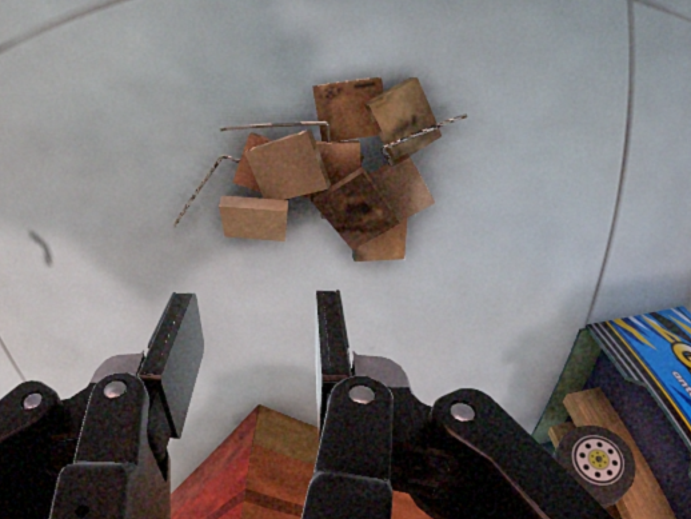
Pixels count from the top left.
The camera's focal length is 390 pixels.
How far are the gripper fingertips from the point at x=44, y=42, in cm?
16.1 cm
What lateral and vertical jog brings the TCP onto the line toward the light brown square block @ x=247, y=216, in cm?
0.9 cm left; 1.1 cm up
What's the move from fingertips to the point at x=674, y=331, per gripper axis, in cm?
27.6 cm right; 5.6 cm down; 4.6 cm forward
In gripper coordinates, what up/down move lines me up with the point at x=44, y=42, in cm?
9.8 cm up
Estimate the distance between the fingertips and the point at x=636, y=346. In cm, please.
24.0 cm
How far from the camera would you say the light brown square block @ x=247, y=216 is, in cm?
16.2 cm
